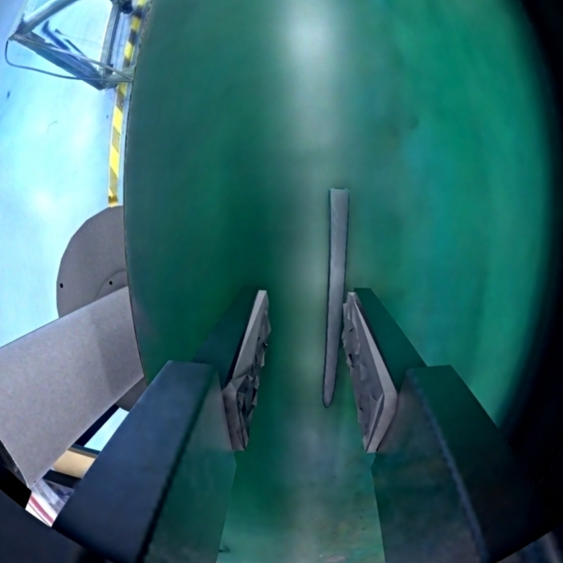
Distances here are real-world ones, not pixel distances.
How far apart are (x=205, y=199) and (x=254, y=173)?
19mm

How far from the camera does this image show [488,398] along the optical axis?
0.099 metres

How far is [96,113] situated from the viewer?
0.779 metres

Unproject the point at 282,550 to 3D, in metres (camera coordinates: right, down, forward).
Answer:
(0.000, 0.192, 0.131)

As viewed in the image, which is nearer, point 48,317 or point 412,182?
point 412,182

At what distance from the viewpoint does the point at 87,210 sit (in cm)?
85.4

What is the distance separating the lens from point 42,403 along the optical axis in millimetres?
202

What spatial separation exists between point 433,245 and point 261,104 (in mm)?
79

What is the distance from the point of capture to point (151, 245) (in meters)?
0.095

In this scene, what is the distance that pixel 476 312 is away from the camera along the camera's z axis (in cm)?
9.2

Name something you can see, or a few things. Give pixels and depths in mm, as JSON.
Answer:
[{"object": "grey metal stick", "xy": [335, 200], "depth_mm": 85}]

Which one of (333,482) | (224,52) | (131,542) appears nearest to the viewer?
(131,542)

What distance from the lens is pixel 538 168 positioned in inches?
3.05

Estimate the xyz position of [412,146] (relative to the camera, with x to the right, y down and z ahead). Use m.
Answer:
(0.046, -0.048, 0.082)

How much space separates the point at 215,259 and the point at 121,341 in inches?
14.77

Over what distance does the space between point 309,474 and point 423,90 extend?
0.568 ft

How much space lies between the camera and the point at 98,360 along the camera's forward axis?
314mm

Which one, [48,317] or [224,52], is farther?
[48,317]
